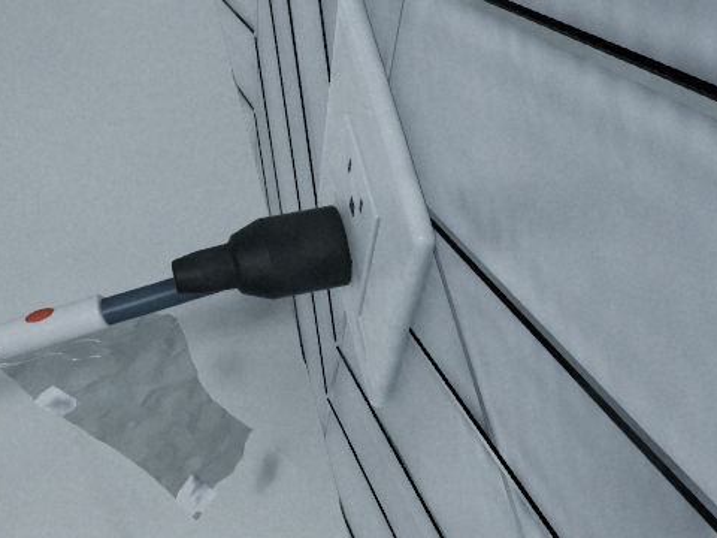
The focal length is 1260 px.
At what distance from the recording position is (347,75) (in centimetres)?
33.9

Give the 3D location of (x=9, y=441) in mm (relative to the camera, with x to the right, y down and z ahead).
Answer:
(-159, 79, 579)

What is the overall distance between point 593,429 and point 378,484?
25.1cm

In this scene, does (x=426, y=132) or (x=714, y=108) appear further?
(x=426, y=132)

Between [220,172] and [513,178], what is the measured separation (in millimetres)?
424

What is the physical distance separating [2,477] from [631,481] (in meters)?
0.42

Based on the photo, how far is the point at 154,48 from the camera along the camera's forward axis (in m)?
0.68

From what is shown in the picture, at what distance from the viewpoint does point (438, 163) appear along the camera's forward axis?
0.29 meters

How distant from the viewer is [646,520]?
0.20 meters

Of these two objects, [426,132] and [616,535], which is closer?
[616,535]

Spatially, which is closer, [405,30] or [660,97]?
[660,97]

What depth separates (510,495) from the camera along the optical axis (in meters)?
0.28

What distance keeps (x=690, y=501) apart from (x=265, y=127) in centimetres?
42.6

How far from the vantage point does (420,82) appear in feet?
0.95

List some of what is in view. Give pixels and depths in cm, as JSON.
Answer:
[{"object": "wall socket", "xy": [383, 157], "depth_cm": 31.4}, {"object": "dark cable", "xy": [41, 328], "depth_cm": 37.7}]

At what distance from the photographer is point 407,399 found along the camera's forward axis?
14.85 inches

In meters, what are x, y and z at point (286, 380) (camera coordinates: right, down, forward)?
(-0.034, 0.053, 0.602)

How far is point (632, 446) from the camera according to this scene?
0.20 meters
